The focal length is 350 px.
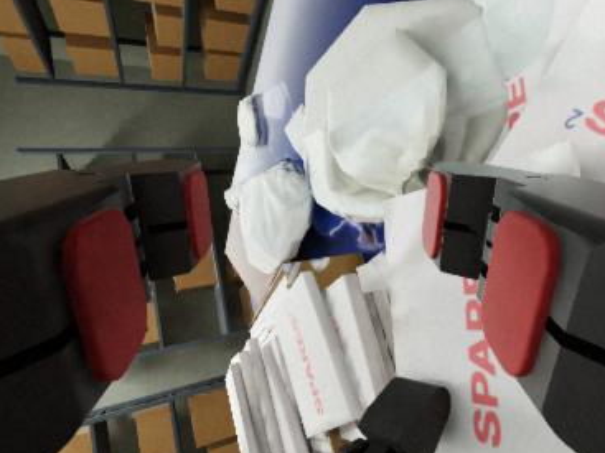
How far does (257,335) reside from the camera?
0.812m

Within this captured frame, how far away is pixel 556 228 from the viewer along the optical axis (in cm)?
6.2

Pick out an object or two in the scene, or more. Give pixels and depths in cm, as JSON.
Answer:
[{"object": "closed white box", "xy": [302, 328], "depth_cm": 47.9}, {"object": "white bag", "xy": [483, 20], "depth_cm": 28.3}]

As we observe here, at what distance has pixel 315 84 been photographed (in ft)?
1.934

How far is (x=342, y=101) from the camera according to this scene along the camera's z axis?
40.3 cm

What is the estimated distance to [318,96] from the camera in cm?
57.4

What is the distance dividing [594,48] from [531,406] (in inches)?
8.48

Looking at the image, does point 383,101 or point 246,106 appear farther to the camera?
point 246,106

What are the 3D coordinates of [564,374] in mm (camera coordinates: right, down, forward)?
(47, 27, 56)

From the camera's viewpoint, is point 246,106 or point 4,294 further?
point 246,106

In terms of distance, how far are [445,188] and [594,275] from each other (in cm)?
8.0

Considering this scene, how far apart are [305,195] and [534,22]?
498 millimetres

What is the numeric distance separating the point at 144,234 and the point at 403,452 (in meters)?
0.190

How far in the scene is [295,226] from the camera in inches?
28.53

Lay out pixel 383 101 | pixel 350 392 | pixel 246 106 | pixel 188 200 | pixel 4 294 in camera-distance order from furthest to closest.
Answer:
pixel 246 106 > pixel 350 392 > pixel 383 101 > pixel 188 200 > pixel 4 294

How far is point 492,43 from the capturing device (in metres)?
0.278

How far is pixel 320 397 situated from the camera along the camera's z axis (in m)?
0.435

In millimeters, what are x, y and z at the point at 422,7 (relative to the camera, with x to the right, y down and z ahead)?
(116, -199, 343)
